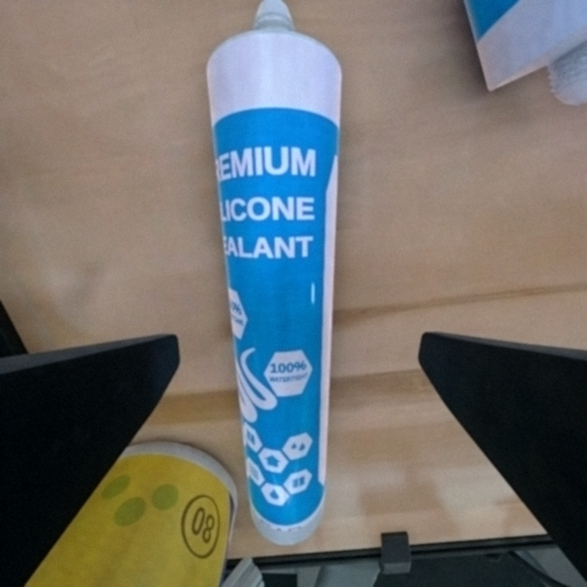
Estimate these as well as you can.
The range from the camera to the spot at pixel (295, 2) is 9.5 cm.
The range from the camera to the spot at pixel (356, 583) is 38.0 cm.
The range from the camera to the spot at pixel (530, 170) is 11.4 cm.
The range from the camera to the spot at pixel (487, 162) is 11.3 cm.
